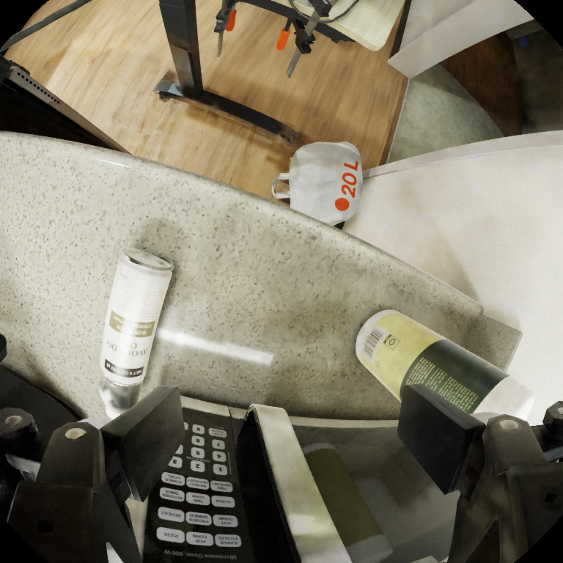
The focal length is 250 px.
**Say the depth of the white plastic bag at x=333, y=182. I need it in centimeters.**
87.2

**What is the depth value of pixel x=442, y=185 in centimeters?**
56.2

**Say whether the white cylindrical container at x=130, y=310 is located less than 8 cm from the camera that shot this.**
Nope

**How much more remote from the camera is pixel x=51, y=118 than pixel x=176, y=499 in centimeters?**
12.5

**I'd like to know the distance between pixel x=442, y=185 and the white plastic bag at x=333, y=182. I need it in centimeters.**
41.1

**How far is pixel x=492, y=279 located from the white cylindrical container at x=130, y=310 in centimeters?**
57.9

